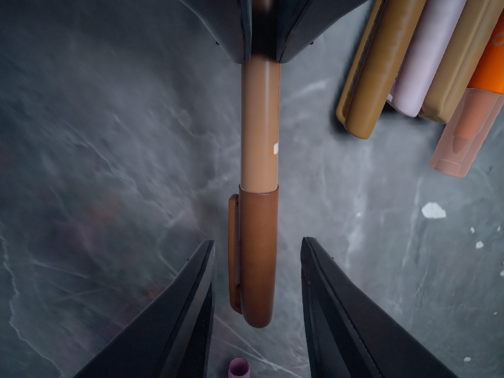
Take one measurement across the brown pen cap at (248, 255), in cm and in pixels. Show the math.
Real size ≈ 1.7 cm
Endpoints: (228, 255), (276, 256)
Apparent size = √((276 − 228)² + (256 − 255)²) = 48 px
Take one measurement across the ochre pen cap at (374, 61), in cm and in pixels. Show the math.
Real size ≈ 1.8 cm
Endpoints: (355, 54), (398, 71)
Apparent size = √((398 − 355)² + (71 − 54)²) = 46 px
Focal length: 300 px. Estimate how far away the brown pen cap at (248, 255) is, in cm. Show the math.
Depth = focal length × real size / apparent size = 300 × 1.7 / 48 = 10.6 cm
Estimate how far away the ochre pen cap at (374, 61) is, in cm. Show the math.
Depth = focal length × real size / apparent size = 300 × 1.8 / 46 = 11.7 cm
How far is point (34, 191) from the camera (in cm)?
14.5
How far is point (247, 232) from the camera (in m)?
0.099
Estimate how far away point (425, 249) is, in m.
0.162
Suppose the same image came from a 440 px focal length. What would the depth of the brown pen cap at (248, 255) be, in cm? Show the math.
Depth = focal length × real size / apparent size = 440 × 1.7 / 48 = 15.6 cm
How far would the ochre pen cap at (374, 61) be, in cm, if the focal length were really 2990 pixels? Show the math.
Depth = focal length × real size / apparent size = 2990 × 1.8 / 46 = 117.0 cm
